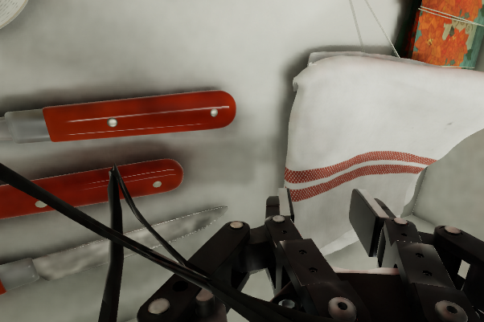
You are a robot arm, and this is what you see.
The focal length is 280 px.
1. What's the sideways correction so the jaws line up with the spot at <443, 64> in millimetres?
119 millimetres to the right.
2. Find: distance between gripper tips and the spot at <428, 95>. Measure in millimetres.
101 millimetres.
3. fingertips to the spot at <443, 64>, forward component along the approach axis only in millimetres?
115 millimetres.
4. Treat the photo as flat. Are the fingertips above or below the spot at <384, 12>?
Below.
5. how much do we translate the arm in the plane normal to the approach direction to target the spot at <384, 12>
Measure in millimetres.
53 millimetres to the right / 114 millimetres up.
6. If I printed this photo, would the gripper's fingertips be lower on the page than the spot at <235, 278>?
No.
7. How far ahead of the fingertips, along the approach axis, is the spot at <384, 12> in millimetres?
87 millimetres.
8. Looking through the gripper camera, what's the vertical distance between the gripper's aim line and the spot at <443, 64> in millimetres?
79 millimetres up.
